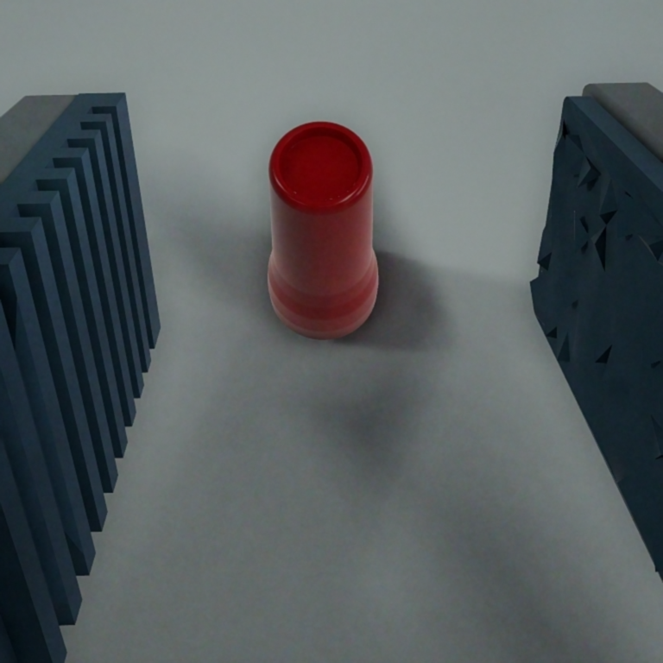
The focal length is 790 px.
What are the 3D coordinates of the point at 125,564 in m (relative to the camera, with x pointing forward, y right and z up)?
(0.094, -0.024, -0.028)

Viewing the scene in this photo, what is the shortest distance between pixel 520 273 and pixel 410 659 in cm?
5.1

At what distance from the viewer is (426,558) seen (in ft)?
0.308

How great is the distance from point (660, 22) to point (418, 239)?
0.172 feet

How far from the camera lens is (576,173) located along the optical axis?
0.066 meters

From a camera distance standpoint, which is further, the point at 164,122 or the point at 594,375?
the point at 164,122

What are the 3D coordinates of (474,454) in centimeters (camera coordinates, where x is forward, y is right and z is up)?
(9.8, 1.8, -1.5)

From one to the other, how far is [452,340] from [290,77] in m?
0.046

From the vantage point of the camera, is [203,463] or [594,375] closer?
[594,375]

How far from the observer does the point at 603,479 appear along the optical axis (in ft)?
0.318

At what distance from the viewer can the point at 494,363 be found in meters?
0.102

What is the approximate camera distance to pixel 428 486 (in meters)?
0.097

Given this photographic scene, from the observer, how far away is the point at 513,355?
10.2 centimetres

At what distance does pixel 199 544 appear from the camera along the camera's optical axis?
0.094 meters

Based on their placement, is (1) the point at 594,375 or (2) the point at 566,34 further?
(2) the point at 566,34

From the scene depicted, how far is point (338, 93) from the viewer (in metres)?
0.115

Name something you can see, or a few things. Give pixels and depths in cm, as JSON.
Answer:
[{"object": "red marker cap", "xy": [305, 184], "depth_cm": 7.5}]

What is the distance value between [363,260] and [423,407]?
23 mm
